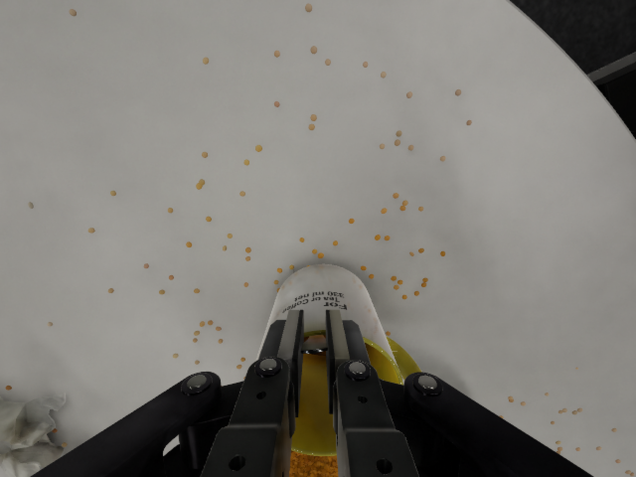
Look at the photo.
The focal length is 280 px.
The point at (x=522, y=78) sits 19.2cm from the camera.
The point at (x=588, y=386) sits 26.7cm from the camera.
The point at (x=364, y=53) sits 18.8cm from the camera.
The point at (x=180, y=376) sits 26.3cm from the camera.
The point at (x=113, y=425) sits 6.3cm from the camera.
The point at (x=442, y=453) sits 7.5cm from the camera.
